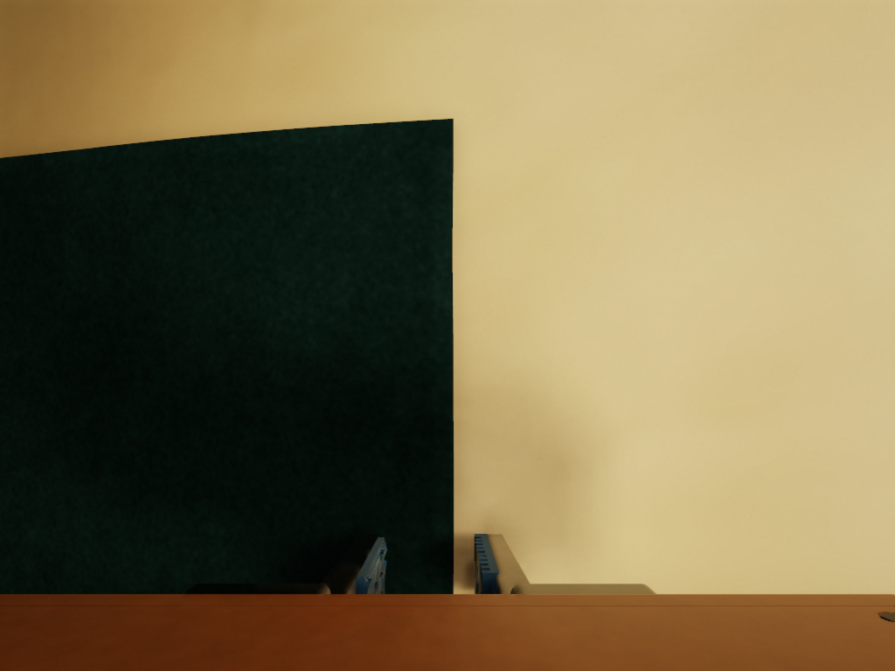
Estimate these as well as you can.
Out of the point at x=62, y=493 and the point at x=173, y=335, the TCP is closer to the point at x=173, y=335.
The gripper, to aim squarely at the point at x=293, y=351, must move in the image up.
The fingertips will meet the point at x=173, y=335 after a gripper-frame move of 10.0 cm to the left, 7.9 cm up and 2.8 cm forward.
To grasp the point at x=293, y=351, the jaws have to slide left.
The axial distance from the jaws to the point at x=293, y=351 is 1.6 cm.
